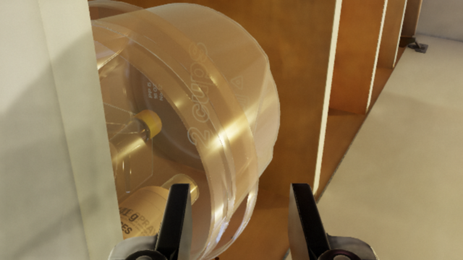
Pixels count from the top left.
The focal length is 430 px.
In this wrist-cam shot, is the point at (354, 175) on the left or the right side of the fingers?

Right.

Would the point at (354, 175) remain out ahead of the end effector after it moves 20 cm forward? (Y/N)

Y.

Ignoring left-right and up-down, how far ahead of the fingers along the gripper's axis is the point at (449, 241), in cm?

Around 22 cm.

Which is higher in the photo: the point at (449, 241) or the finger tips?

The finger tips.

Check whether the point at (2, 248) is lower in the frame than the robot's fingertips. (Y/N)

Y.

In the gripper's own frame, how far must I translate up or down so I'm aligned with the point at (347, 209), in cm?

Down: 18 cm.

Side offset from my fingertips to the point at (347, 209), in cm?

Right: 12 cm.

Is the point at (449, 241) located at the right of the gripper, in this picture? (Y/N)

Y.

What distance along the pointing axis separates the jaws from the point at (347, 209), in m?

Around 0.26 m.

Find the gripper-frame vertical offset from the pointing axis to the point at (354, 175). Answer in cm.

Down: 17 cm.

